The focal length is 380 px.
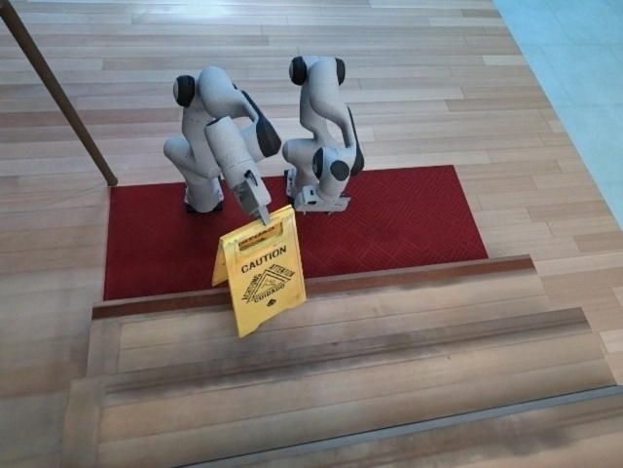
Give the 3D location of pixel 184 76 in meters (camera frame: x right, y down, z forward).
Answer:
(-0.416, -0.515, 1.233)

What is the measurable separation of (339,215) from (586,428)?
1248 mm

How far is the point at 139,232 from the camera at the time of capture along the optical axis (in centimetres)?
175.7

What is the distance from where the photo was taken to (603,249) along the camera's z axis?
6.663 feet

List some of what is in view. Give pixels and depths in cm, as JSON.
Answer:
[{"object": "yellow caution sign", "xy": [274, 261], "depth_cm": 114.4}]

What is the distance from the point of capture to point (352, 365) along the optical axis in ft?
4.36

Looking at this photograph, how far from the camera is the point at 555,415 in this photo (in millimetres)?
1175

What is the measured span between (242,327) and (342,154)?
70.8 centimetres

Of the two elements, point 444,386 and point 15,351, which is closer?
point 444,386

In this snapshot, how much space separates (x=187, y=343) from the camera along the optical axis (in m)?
1.43

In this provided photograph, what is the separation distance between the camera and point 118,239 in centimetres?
173.0

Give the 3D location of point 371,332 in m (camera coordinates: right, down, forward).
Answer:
(0.244, 0.402, 1.534)

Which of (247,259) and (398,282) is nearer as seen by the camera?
(247,259)

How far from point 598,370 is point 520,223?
844 mm

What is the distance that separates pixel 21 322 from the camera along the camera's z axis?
1.53m

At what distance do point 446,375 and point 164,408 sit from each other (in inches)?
37.91

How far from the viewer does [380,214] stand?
195.6cm

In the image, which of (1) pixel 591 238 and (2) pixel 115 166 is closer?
(2) pixel 115 166
